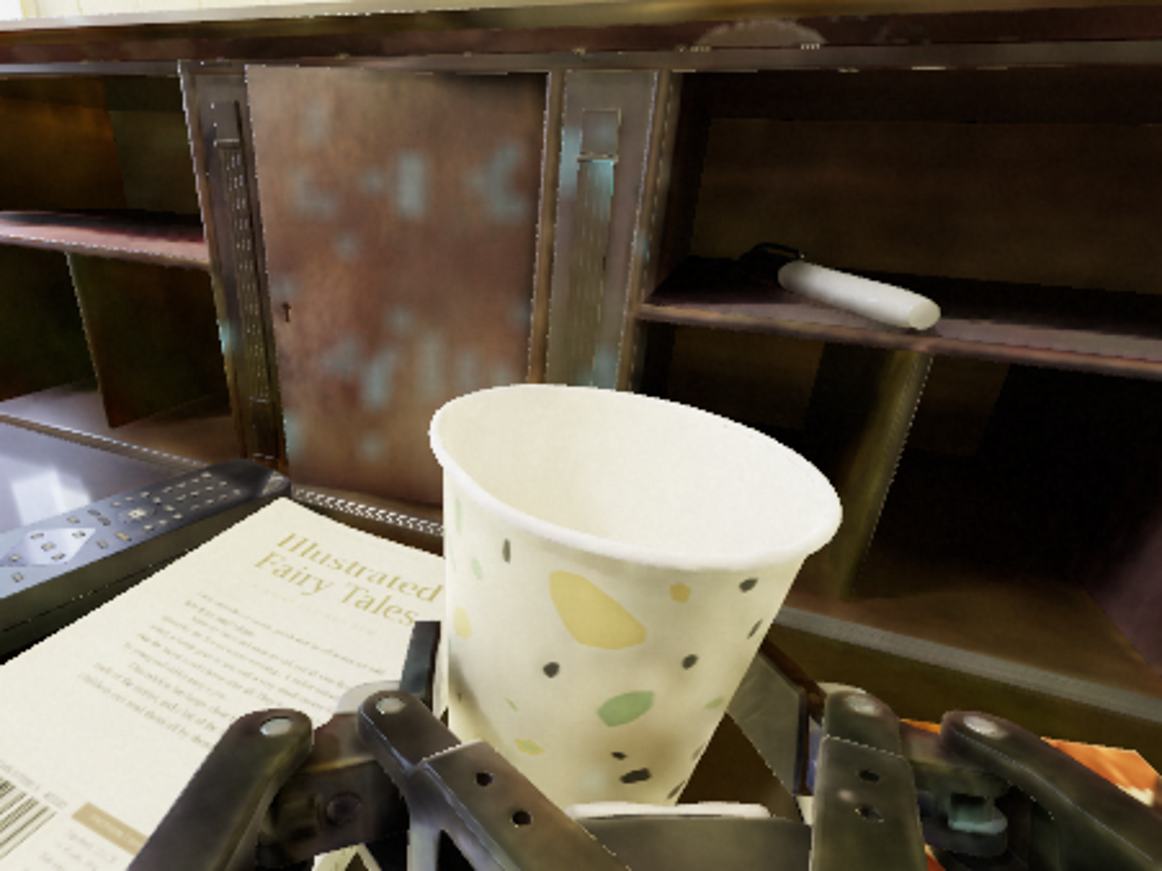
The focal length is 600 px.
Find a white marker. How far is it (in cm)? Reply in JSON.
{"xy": [903, 310], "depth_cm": 23.4}
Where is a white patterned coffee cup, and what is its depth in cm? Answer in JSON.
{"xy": [640, 637], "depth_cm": 10.3}
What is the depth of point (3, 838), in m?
0.151
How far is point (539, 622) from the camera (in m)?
0.109
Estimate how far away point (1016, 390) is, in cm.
41.6
